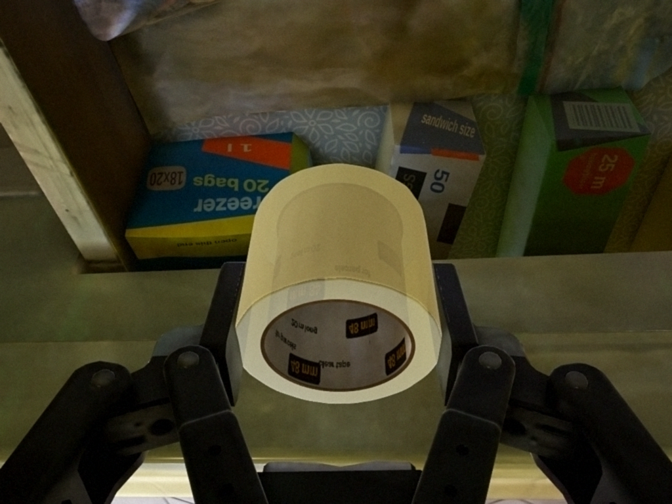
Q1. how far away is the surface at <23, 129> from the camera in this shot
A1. 24.6 cm from the camera.

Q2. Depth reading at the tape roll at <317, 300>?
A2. Close to 14.2 cm.

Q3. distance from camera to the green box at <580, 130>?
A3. I'd say 29.0 cm.

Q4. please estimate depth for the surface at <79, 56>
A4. I'd say 27.5 cm.

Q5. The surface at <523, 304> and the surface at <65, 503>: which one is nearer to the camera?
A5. Should be the surface at <65, 503>.

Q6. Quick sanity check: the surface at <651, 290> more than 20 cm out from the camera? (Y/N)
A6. Y

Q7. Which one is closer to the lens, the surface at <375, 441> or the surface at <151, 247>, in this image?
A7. The surface at <375, 441>.

